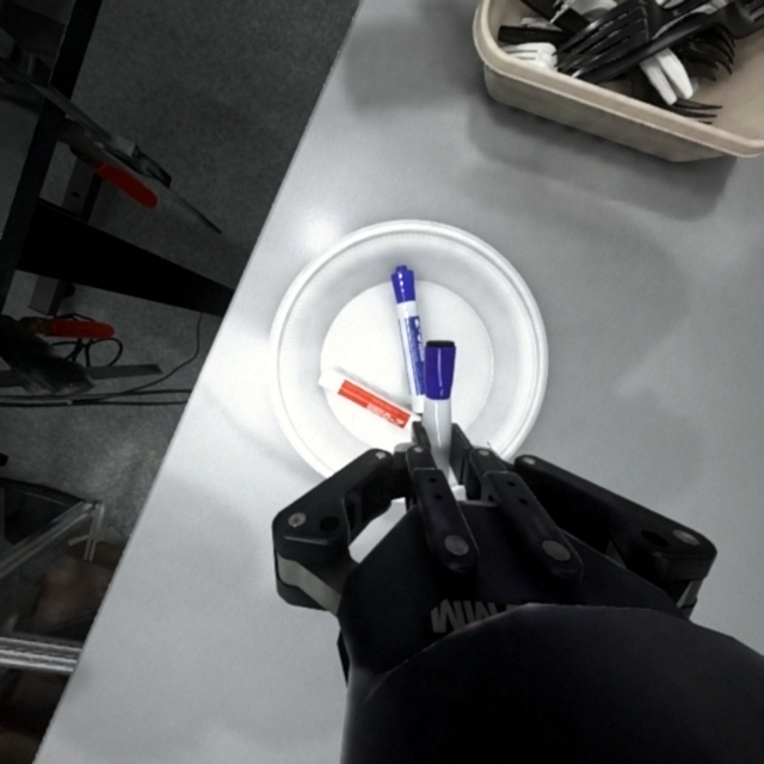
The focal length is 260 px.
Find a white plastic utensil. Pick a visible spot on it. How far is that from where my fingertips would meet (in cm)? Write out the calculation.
Where the fingertips would meet: at (434, 437), depth ≈ 17.0 cm
White plastic utensil: at (664, 62), depth ≈ 18.7 cm
Forward = object depth − fingertip depth = 18.7 − 17.0 = 1.7 cm
Right of the fingertips ≈ 17.0 cm
Down from the fingertips ≈ -26.5 cm
Distance = √(forward² + right² + down²) = √(1.7² + 17.0² + (-26.5)²) = 31.5 cm
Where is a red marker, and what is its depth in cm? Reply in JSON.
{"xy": [338, 381], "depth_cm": 21.6}
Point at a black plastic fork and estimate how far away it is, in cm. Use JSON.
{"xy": [719, 42], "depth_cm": 18.6}
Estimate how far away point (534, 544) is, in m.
0.068
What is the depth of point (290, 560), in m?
0.076
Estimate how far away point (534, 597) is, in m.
0.061
